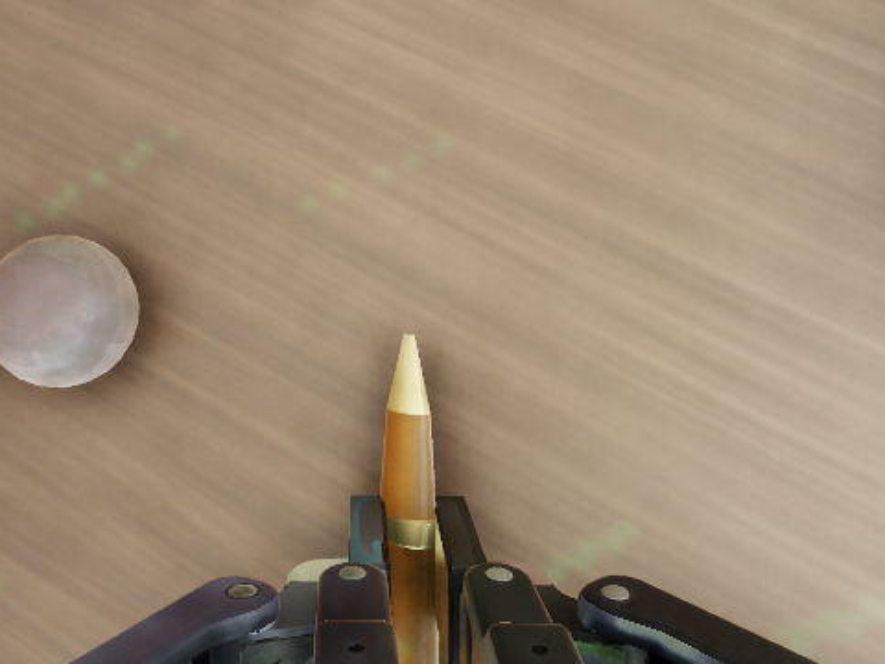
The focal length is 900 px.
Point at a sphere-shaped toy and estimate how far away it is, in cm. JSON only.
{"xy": [28, 297], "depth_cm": 19.4}
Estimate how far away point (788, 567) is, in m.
0.20
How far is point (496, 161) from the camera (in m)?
0.21
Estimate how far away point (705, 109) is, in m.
0.20
